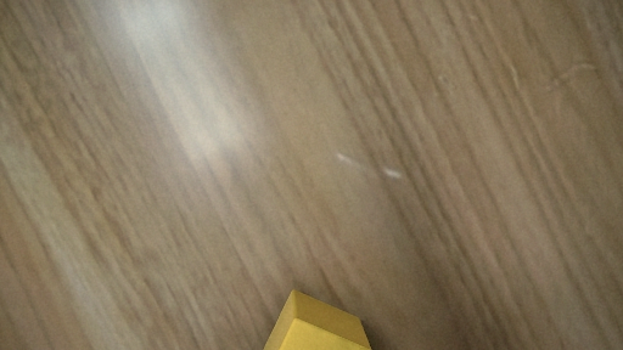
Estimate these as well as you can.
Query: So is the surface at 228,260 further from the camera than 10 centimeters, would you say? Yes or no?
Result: Yes
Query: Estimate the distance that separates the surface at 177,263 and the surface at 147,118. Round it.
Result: 5 centimeters
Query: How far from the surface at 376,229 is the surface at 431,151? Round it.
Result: 3 centimeters
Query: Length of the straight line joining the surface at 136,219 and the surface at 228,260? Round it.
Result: 3 centimeters
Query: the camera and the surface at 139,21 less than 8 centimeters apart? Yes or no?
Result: No
